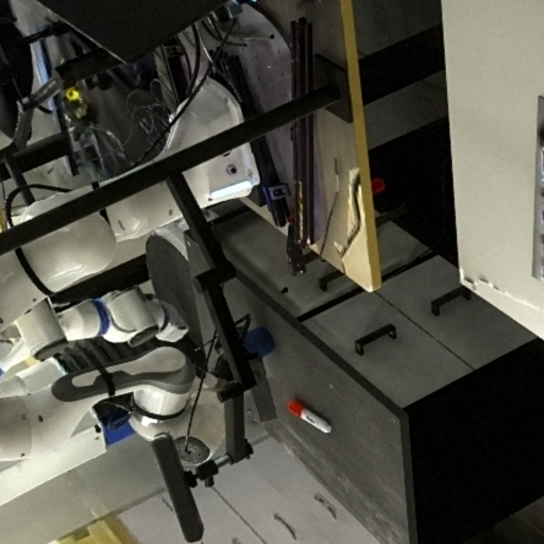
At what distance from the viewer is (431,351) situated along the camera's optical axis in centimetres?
263.2

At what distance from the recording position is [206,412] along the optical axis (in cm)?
258.6

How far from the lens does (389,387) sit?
8.412ft

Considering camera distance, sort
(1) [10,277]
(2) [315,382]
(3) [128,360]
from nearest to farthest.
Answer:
(1) [10,277] < (3) [128,360] < (2) [315,382]

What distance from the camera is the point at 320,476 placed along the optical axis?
291.7 cm

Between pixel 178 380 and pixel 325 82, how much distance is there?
1.999 feet

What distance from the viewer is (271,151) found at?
2.526 meters

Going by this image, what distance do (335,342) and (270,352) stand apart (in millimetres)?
203

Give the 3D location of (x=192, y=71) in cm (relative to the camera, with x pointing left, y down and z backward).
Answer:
(14.4, -36.5, -267.3)

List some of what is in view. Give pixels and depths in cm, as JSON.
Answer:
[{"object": "cabinet drawer", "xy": [390, 340], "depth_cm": 267.0}]

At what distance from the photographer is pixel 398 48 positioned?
290.9 cm

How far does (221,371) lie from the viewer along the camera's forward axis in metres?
2.705

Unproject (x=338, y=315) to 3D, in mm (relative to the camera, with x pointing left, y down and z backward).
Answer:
(-126, 82, -2747)

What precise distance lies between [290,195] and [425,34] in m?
0.601

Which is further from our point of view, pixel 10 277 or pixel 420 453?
pixel 420 453

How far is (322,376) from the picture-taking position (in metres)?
2.701

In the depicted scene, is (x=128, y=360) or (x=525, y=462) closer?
(x=128, y=360)

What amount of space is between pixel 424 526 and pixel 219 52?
94.1 centimetres
